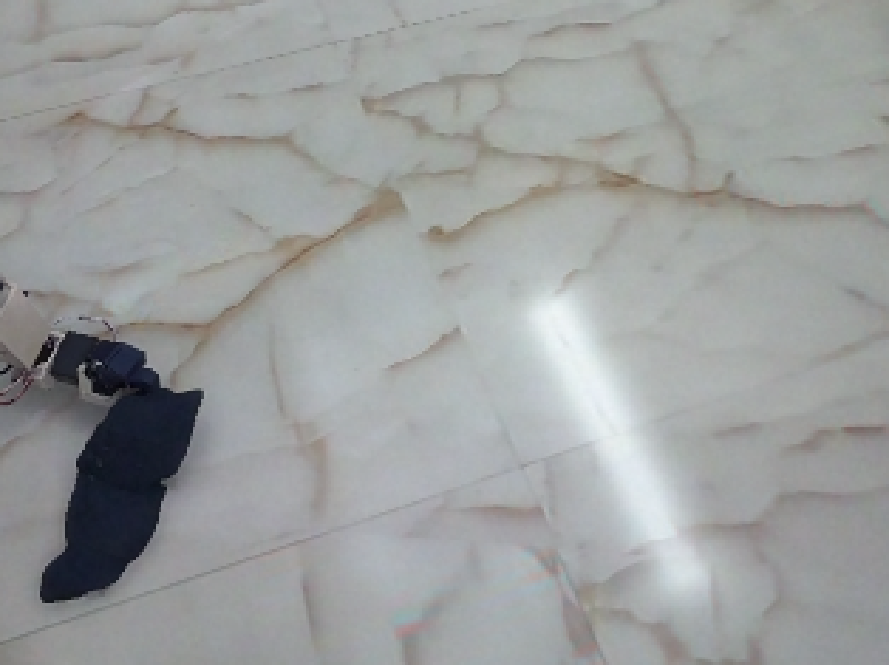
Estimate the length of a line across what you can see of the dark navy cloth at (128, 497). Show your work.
Physical size ≈ 8.4 cm
Edges: (76, 476), (160, 511)
Size in pixels = sqrt((160 - 76)^2 + (511 - 476)^2) = 91 px
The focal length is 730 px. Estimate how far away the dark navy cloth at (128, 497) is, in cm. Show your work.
Depth = focal length * physical size / size in pixels = 730 * 8.4 / 91 = 67.4 cm
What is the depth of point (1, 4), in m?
1.025
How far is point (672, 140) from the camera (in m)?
0.890
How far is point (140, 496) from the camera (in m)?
0.666
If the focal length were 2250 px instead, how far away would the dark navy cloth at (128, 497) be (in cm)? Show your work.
Depth = focal length * physical size / size in pixels = 2250 * 8.4 / 91 = 207.7 cm
